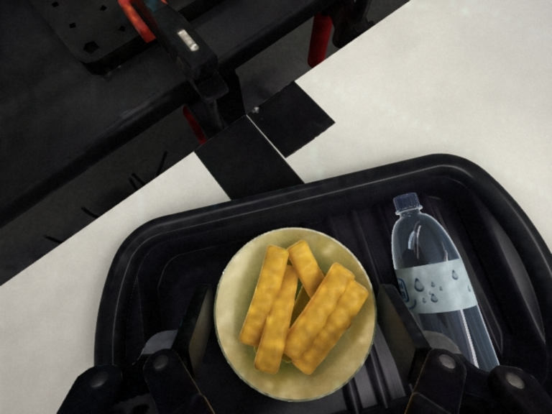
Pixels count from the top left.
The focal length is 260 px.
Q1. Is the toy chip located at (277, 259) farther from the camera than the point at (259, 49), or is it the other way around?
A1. The point at (259, 49), it's more distant.

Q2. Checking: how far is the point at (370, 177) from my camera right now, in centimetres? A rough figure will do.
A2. Roughly 16 cm from the viewpoint.

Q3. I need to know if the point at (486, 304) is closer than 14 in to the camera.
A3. Yes

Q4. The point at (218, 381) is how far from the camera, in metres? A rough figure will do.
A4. 0.16 m from the camera.

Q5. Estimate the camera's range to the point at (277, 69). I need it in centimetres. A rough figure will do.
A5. It's 117 cm away.

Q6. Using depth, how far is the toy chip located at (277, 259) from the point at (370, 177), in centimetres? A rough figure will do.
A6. It comes to 8 cm.

